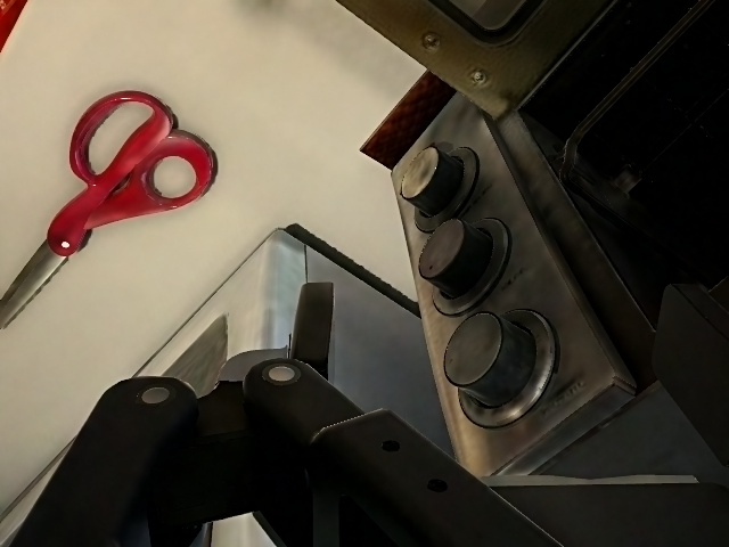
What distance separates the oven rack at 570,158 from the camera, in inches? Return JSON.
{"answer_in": 11.3}
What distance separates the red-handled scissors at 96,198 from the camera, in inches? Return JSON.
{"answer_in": 17.5}
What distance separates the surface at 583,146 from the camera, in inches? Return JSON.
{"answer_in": 15.2}
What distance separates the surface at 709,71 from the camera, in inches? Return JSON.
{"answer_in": 14.7}
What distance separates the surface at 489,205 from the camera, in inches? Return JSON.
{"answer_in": 13.0}
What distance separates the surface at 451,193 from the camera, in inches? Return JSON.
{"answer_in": 13.8}
